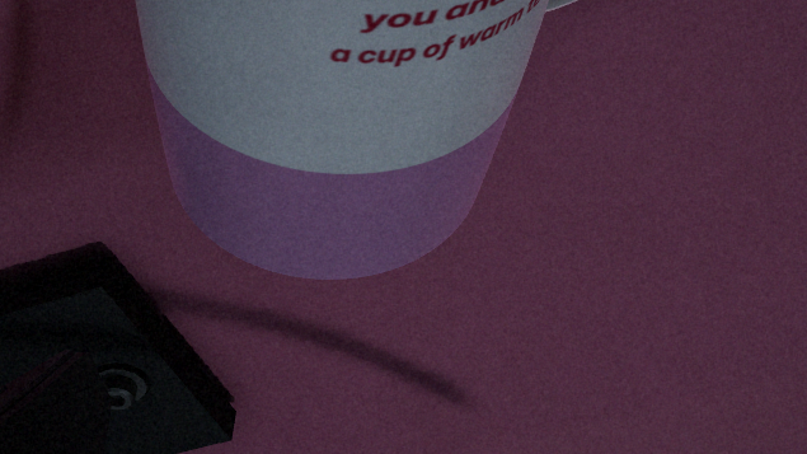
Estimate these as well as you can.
pixel column 732, row 143 left-right relation to gripper = Right
fingertips → pixel column 450, row 160 = 0.09 metres
end effector to pixel column 732, row 143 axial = 0.14 metres
